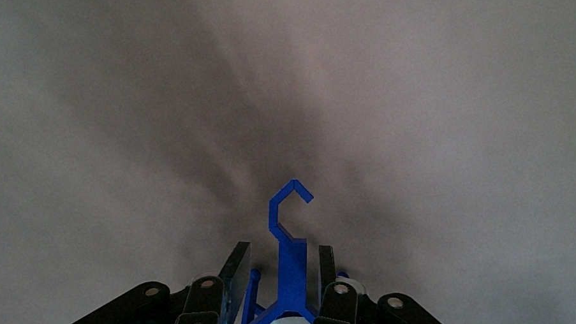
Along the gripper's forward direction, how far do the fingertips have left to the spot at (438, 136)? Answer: Approx. 0.017 meters.
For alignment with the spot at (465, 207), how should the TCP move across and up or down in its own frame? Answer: Right 0.112 meters; up 0.019 meters.
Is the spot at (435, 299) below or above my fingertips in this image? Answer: Below.
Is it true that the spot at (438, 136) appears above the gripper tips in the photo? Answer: Yes.
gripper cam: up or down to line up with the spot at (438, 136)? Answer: Up.
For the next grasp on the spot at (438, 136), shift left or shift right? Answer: Right.
